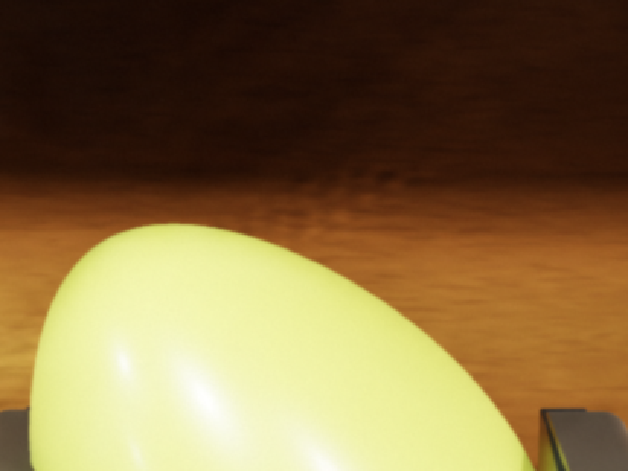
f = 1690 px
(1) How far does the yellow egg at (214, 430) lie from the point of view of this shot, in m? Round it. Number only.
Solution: 0.11
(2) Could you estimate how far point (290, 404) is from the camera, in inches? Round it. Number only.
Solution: 4
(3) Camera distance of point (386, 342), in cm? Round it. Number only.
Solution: 12
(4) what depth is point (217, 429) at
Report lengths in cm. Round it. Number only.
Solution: 11
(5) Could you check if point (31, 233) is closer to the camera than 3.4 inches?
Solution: No.
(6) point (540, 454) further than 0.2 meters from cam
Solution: No.
